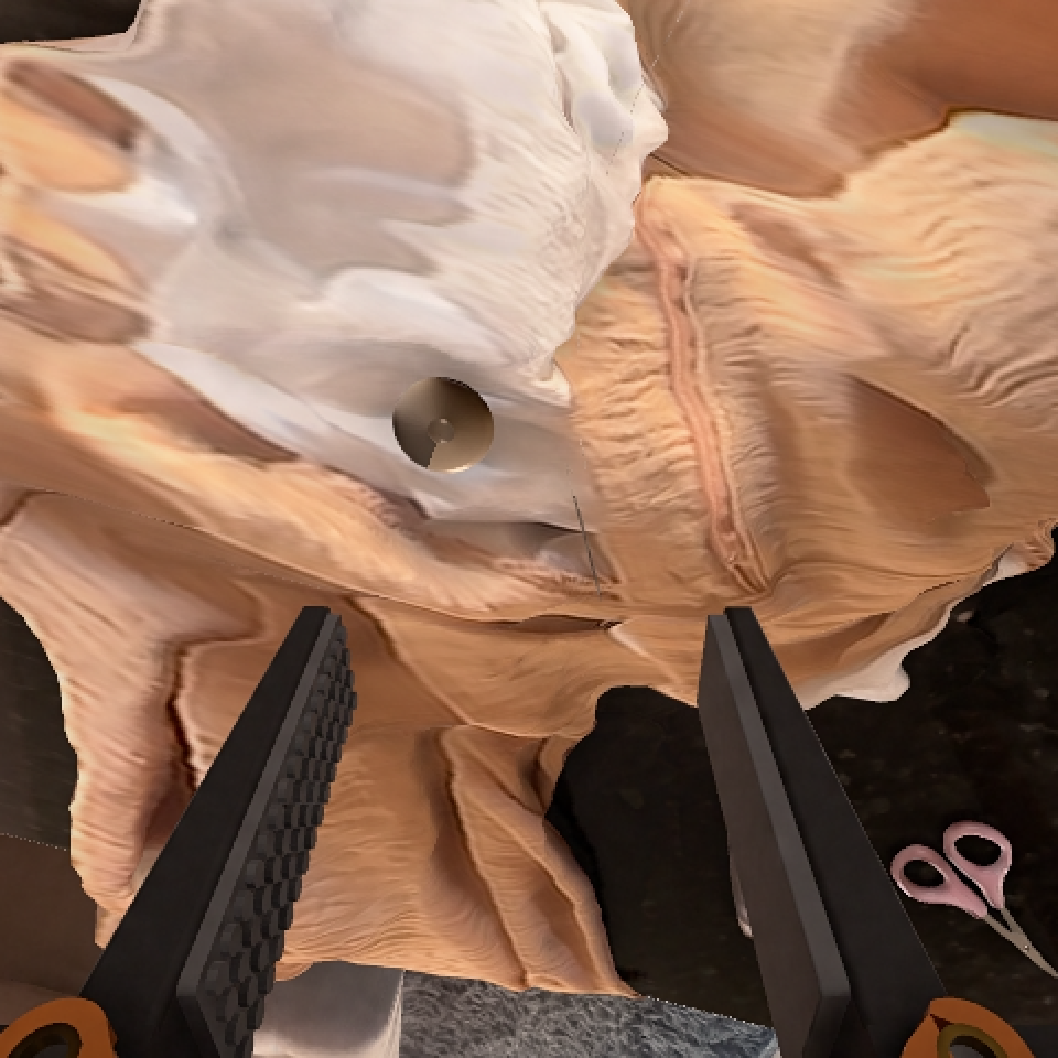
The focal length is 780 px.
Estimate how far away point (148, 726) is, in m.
0.260
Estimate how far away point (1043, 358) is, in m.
0.158
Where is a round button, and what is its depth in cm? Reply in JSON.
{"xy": [437, 413], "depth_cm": 16.8}
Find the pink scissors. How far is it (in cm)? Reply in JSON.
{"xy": [992, 887], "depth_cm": 29.0}
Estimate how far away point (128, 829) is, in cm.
26.2
